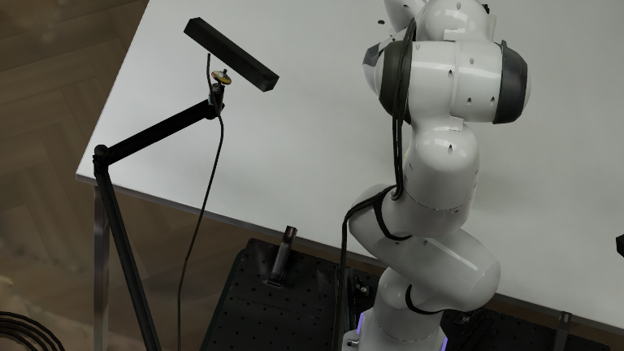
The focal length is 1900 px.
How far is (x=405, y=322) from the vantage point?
297.9 centimetres

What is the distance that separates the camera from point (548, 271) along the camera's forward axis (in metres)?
3.41

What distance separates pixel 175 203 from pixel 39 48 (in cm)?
118.9

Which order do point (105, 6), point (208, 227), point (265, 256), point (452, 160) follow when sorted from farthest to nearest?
point (105, 6)
point (208, 227)
point (265, 256)
point (452, 160)

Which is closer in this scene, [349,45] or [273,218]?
[273,218]

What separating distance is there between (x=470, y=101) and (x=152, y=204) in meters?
1.74

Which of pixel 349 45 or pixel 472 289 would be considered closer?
pixel 472 289

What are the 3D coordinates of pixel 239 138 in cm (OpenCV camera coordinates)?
(-13.4, -6.8, 350.6)

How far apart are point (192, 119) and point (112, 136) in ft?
1.28

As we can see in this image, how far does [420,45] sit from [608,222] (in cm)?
95.3

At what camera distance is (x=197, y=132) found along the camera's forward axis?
350.5 cm

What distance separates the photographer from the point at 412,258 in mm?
2851

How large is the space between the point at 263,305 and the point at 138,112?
493 millimetres

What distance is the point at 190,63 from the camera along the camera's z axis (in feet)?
11.79

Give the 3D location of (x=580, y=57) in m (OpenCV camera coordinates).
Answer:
(0.521, -0.229, 3.694)

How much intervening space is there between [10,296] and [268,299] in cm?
102.1

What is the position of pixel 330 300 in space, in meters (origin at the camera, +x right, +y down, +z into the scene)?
(0.031, 0.214, 3.264)

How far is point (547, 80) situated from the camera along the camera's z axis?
3653mm

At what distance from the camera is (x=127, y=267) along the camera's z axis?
297.9cm

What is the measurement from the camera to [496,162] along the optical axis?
353.2 centimetres

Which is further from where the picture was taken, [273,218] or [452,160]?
[273,218]

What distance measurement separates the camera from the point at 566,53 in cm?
369.6

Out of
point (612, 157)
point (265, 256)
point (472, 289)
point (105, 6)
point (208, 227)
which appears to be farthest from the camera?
point (105, 6)
